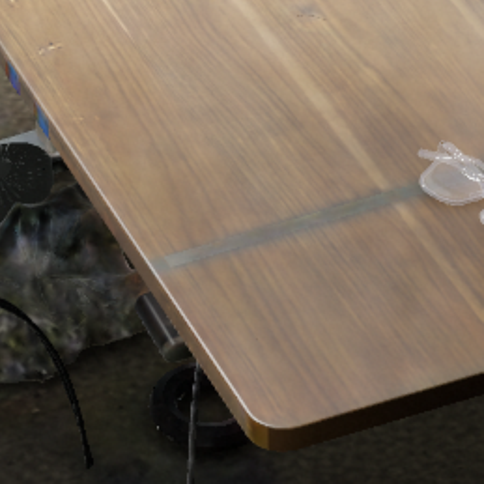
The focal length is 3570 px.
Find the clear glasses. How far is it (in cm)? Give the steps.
Location: (458, 185)
Opposite edges: (451, 143), (451, 205)
Size in the image = 205 - 143 = 62 px
Actual size ~ 5.4 cm
Depth = focal length * actual size / size in the image = 3570 * 5.4 / 62 = 310.9 cm
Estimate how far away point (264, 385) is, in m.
2.777
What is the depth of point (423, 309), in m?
2.840
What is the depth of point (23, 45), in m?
3.150
